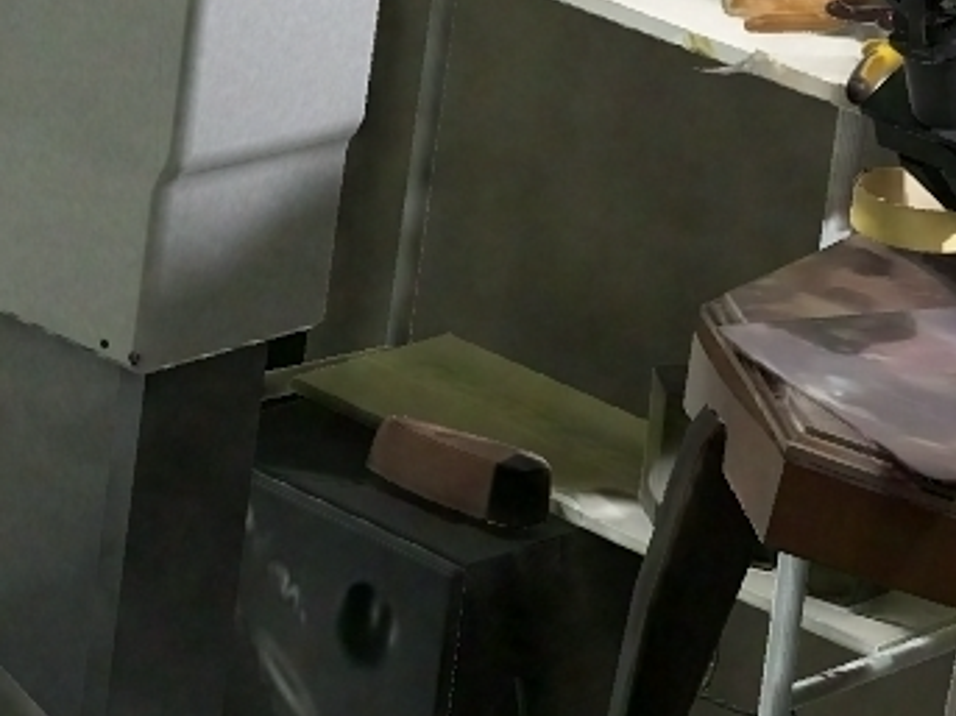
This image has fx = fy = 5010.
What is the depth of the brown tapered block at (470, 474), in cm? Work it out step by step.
Real span ≈ 14.4 cm
Edge pixels: (373, 442), (551, 501)
Span in pixels = √((551 - 373)² + (501 - 442)²) = 188 px
Distance = focal length × real span / span in pixels = 5010 × 14.4 / 188 = 383.7 cm
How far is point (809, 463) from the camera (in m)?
2.967
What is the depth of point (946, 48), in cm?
293.8
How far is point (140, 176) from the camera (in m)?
2.758
